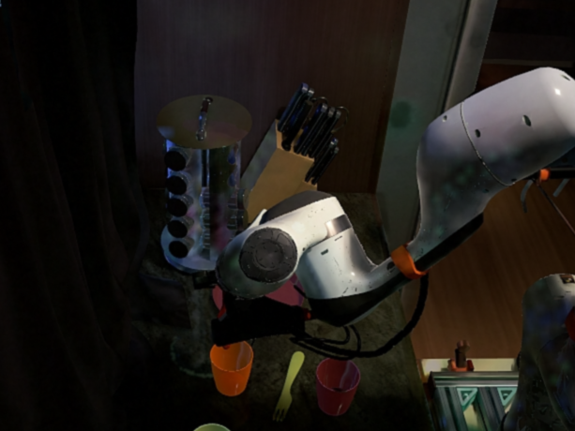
Query: Which of these two is further from the camera: the point at (61, 207), the kitchen knife at (322, 126)?
Result: the kitchen knife at (322, 126)
Query: Could you estimate how far the point at (289, 236) is from the camera? Answer in metres.
Result: 0.90 m
Query: Is the spice jar at (180, 223) farther from the camera than the point at (257, 303), or is it the other way around?
Result: the spice jar at (180, 223)
Query: Using depth, how far is the point at (289, 236) from the orange cup at (233, 368)? Answer in metres.
Result: 0.54 m
Query: How far from the kitchen knife at (322, 126) is the point at (183, 275)? Answer in metres.
Result: 0.43 m
Query: In terms of distance from the camera, does the point at (373, 51) exceed the point at (430, 412)? Reply YES or NO.
Result: YES
